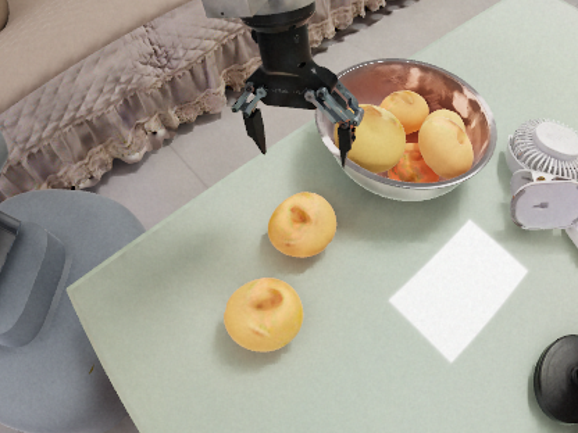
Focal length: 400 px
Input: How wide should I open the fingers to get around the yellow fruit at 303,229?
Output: 0.086 m
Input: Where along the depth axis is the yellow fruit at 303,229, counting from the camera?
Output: 0.490 m
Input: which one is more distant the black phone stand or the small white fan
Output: the small white fan
